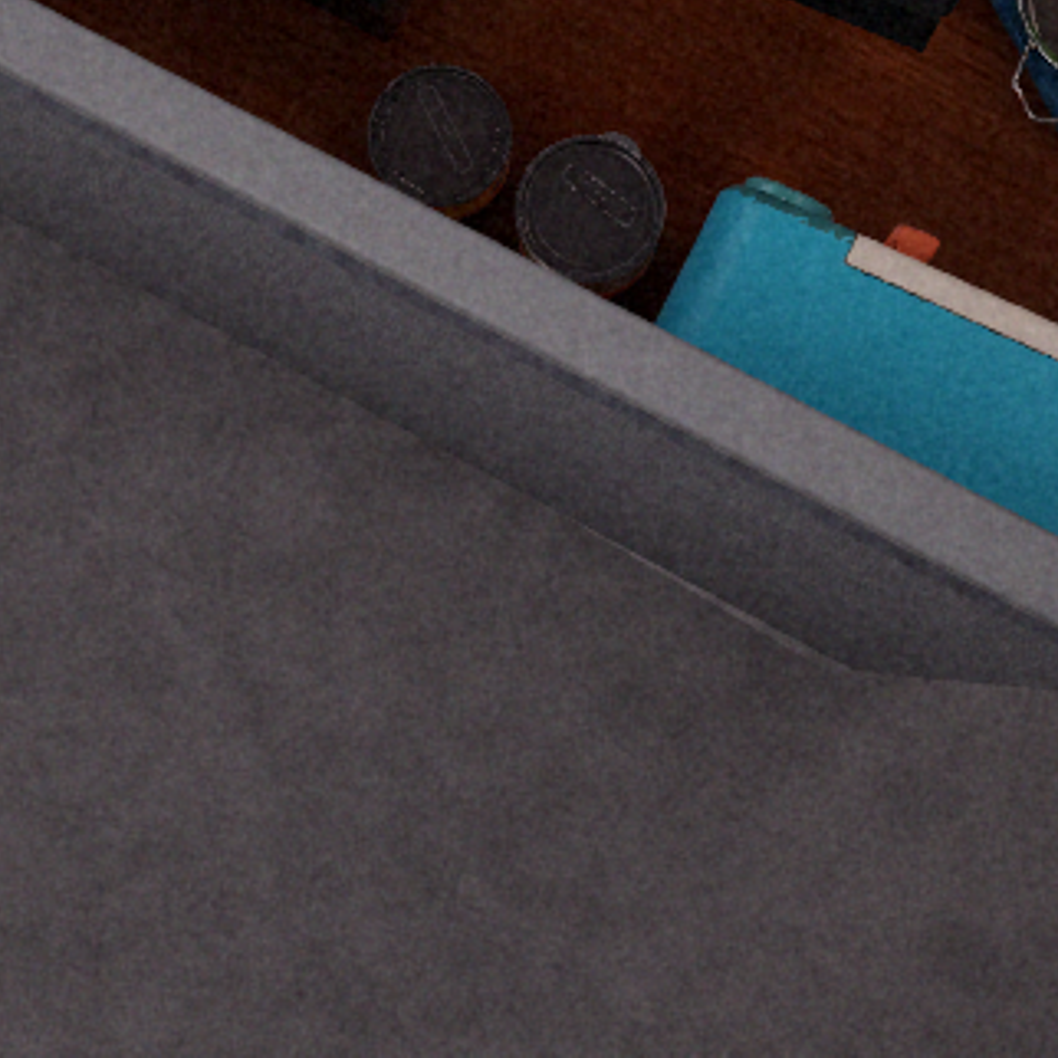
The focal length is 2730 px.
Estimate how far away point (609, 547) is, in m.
2.045
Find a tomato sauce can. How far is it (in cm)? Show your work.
Location: (579, 248)
Edge pixels: (522, 176), (657, 243)
Span in pixels = sqrt((657 - 522)^2 + (243 - 176)^2) = 151 px
True span ≈ 6.8 cm
Distance from the camera = focal length * true span / span in pixels = 2730 * 6.8 / 151 = 122.9 cm
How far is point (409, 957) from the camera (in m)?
2.019
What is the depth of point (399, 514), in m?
2.064
